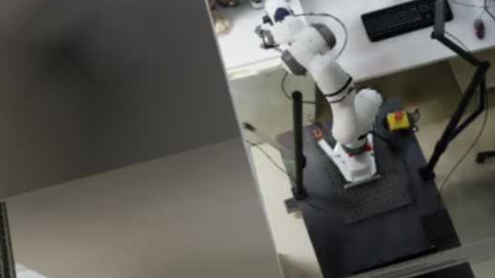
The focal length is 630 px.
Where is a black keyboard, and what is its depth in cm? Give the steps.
Pixel: (399, 18)
Edges: (365, 29), (449, 5)
Apparent span = √((449 - 365)² + (29 - 5)²) = 87 px
Real span ≈ 45.1 cm
Distance from the camera = focal length × real span / apparent span = 630 × 45.1 / 87 = 326.6 cm
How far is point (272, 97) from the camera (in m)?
3.323
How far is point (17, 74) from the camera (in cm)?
104.1
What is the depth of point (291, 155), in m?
2.442
